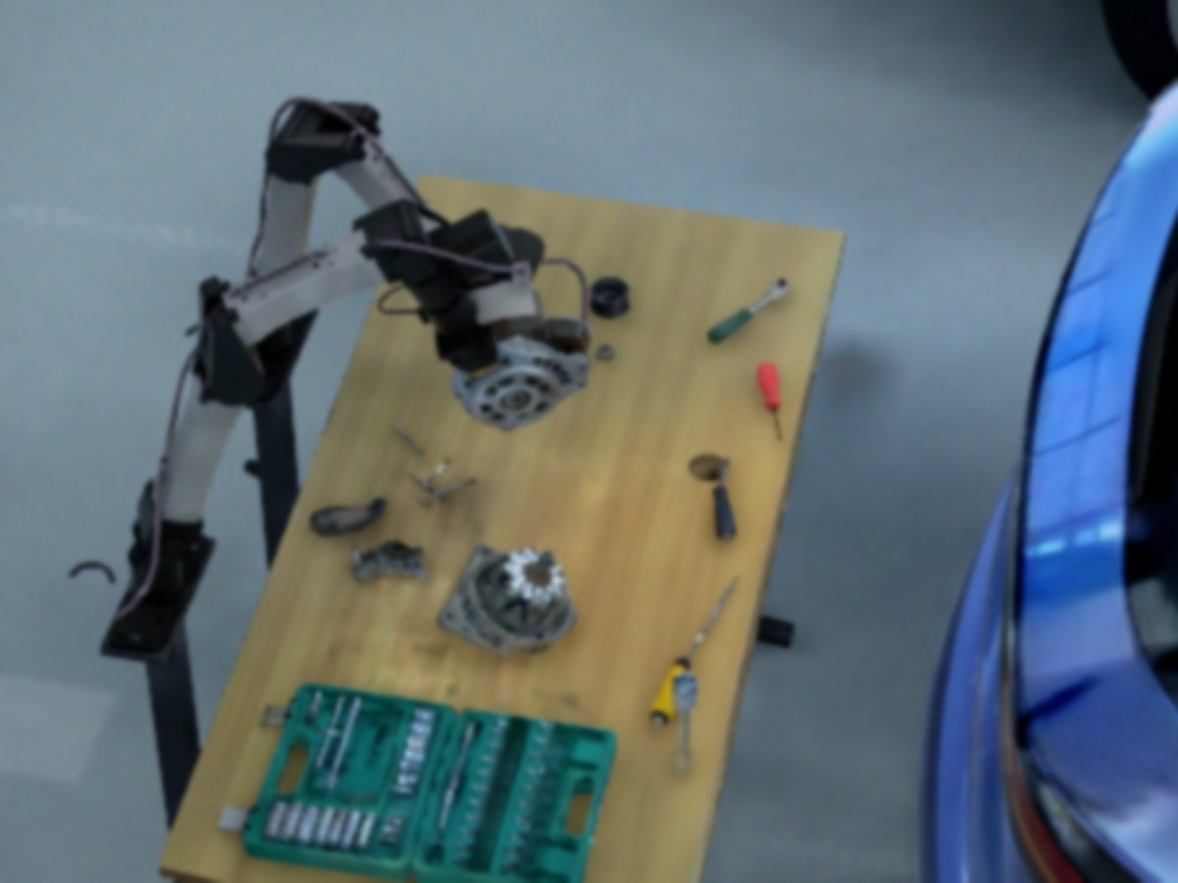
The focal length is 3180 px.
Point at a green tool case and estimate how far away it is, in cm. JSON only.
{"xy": [518, 779], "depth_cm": 371.1}
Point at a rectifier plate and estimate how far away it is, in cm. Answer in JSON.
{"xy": [408, 560], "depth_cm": 398.3}
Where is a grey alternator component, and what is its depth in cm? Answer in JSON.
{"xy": [471, 620], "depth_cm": 386.0}
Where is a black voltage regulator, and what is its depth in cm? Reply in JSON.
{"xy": [359, 521], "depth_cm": 402.8}
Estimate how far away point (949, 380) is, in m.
5.378
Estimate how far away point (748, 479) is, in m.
4.126
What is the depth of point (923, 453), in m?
5.244
